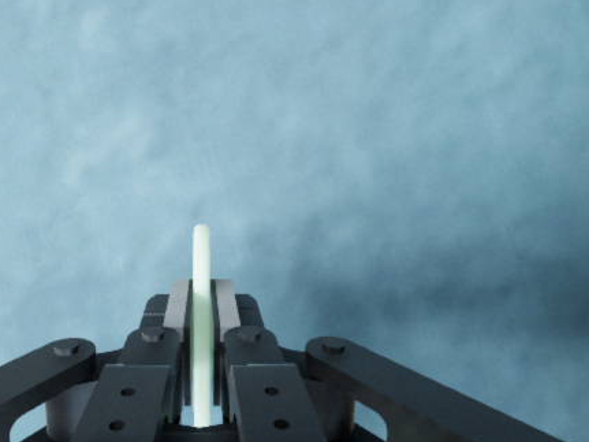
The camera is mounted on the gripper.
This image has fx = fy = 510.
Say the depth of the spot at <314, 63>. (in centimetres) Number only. 19.5
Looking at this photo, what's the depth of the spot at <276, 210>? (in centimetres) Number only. 19.8
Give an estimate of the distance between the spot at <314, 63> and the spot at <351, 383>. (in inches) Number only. 5.1
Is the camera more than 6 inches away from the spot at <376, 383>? nope
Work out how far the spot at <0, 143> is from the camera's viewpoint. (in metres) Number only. 0.222
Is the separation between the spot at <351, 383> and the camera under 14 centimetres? yep
